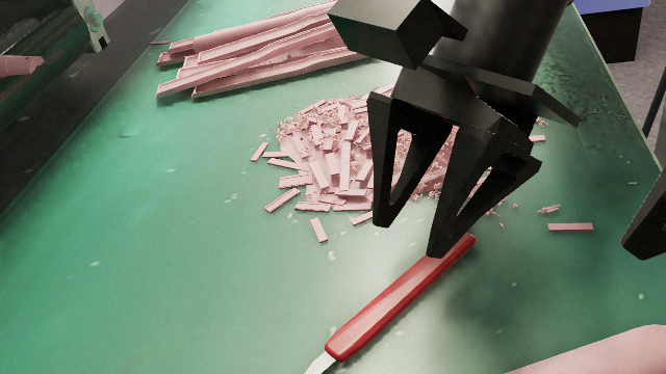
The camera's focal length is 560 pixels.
- the red handled knife at (409, 283) range from camera (cm): 33.2
- farther one between point (127, 77) and point (402, 298): point (127, 77)
- the long pink channel at (301, 41) / the red handled knife at (409, 283) distance (cm): 34.9
- distance camera to the long pink channel at (301, 41) (cm): 59.6
- distance from point (288, 276) to point (127, 77) (cm): 42.6
- farther from viewpoint point (303, 52) vs point (372, 318): point (303, 52)
- point (492, 14) range from camera (cm): 28.5
